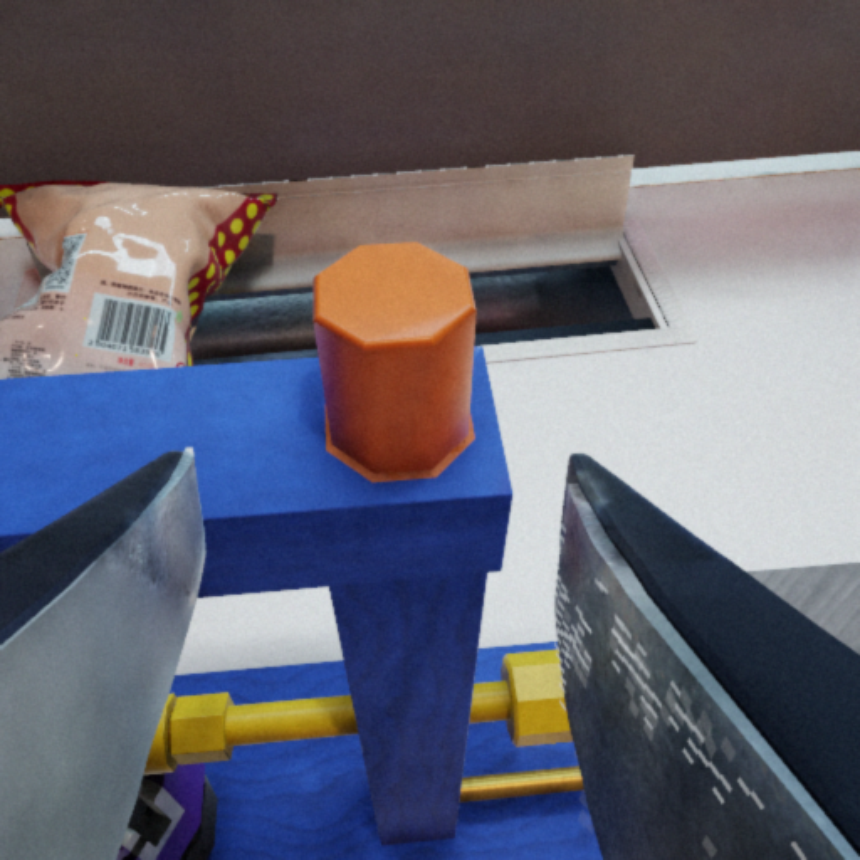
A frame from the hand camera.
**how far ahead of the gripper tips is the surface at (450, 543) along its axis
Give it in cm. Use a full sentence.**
Along the gripper's pointing direction, the surface at (450, 543) lies ahead of the fingertips by 2.8 cm.

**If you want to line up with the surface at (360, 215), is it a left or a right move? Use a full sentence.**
Aligning the TCP with the surface at (360, 215) requires a shift to the left.

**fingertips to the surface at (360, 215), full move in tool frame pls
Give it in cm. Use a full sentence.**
In the end effector's own frame, reaching the surface at (360, 215) takes a move of 3.9 cm to the left, 8.0 cm down and 41.8 cm forward.

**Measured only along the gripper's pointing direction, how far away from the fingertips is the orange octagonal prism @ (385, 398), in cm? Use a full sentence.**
The along-axis distance from the fingertips to the orange octagonal prism @ (385, 398) works out to 2.2 cm.

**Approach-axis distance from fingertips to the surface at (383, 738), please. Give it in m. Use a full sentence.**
Measured along the approach axis, the fingertips are short of the surface at (383, 738) by 0.058 m.

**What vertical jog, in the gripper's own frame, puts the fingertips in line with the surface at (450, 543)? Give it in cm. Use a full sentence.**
The up/down offset of the surface at (450, 543) from the tool axis, in the gripper's own frame, is 2.6 cm down.

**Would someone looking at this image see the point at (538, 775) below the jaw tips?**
Yes.

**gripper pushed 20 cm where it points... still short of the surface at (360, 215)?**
yes

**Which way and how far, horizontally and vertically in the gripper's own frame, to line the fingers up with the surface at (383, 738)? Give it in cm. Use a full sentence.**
To center the surface at (383, 738) on the tool axis, the gripper moves 0.6 cm to the left and 10.9 cm down.

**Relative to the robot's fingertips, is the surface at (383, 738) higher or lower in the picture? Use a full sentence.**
In the picture, the surface at (383, 738) appears lower than the robot's fingertips.

